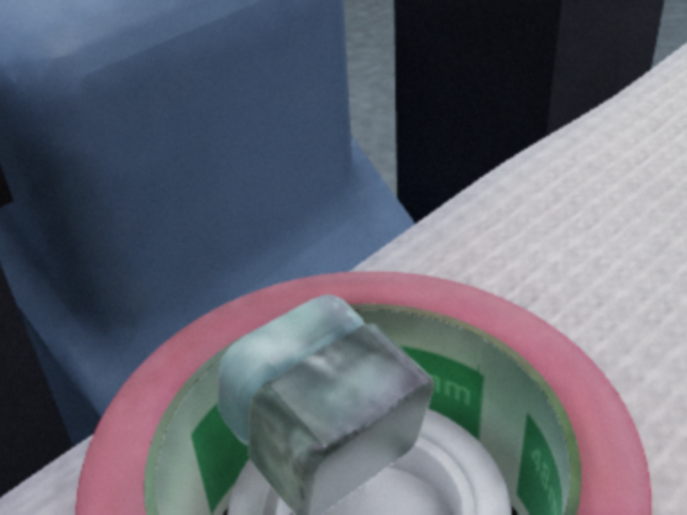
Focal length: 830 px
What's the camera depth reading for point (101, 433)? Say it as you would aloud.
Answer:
Sixteen centimetres.
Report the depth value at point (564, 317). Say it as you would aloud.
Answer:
Twenty-four centimetres.
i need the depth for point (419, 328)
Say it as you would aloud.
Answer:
Eighteen centimetres.
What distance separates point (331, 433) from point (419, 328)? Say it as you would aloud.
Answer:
Five centimetres.
